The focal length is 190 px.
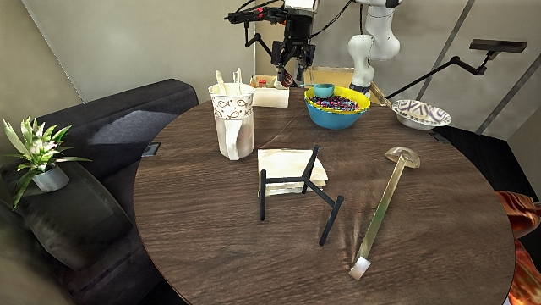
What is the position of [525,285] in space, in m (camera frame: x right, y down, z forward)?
(0.706, 0.366, 0.537)

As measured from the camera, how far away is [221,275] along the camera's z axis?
253 mm

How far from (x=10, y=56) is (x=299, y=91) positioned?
1.392 m

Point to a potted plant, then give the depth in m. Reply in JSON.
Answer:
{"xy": [55, 175], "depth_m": 0.847}

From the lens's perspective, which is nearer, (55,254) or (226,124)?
(226,124)

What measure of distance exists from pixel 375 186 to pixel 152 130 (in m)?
1.445

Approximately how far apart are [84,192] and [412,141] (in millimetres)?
1284

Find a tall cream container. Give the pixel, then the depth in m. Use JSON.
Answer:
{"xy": [231, 130], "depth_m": 0.360}

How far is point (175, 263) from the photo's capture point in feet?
0.861

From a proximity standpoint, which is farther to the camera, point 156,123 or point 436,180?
point 156,123

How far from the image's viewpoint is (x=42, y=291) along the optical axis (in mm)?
672

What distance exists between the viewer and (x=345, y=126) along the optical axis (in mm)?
530

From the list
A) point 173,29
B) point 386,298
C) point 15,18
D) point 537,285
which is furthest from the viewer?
point 173,29

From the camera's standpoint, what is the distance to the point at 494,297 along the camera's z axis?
0.804 ft

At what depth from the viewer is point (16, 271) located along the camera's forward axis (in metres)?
0.635

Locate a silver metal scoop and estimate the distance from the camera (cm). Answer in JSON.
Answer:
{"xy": [359, 265], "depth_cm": 24.1}

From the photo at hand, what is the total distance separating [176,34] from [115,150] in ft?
3.278

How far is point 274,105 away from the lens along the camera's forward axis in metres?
0.639

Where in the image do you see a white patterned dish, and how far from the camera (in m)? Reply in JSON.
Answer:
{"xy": [414, 108], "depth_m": 0.623}

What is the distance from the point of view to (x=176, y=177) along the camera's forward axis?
1.259 feet

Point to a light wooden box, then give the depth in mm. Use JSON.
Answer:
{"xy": [282, 96], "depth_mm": 617}

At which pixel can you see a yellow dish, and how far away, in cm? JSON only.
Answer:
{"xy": [347, 91], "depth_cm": 59.6}

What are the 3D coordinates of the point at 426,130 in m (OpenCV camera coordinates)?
(0.455, -0.065, 0.566)
